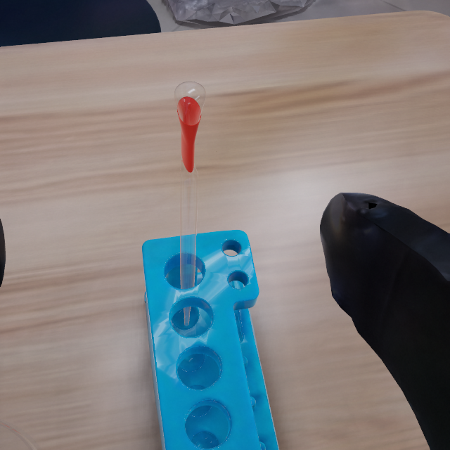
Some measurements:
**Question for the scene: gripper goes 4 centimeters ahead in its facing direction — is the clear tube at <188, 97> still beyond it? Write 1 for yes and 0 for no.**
1

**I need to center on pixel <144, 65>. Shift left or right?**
left

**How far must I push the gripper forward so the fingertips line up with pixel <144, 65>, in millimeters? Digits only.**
294

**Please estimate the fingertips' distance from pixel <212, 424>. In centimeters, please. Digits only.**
17.1

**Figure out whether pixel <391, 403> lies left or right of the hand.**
right

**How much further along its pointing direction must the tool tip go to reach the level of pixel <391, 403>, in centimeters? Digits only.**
5.3

